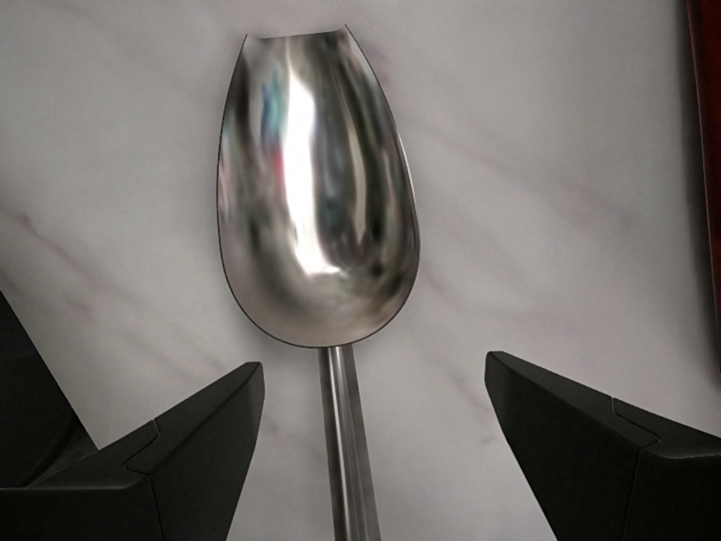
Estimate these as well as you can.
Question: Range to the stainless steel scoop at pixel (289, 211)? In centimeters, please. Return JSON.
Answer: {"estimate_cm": 23.4}

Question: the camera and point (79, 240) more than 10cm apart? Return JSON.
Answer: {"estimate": true}

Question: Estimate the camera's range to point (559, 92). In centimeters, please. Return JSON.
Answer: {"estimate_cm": 26.3}

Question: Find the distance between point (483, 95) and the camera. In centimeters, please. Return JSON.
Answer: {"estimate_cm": 25.5}

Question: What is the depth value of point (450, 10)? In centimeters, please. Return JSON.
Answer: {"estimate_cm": 25.1}

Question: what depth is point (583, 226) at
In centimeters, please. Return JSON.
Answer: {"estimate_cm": 26.8}

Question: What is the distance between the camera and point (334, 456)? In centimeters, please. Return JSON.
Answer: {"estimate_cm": 17.5}

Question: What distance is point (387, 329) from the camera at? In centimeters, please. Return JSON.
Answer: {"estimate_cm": 24.8}

